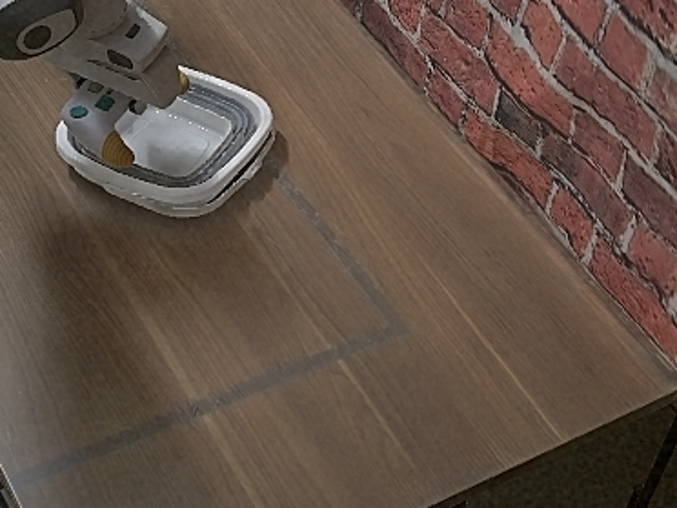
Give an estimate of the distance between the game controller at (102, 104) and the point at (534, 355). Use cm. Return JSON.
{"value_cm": 60}
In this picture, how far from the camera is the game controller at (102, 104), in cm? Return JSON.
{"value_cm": 168}
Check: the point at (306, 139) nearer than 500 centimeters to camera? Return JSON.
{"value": true}
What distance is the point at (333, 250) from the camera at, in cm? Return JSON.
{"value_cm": 172}
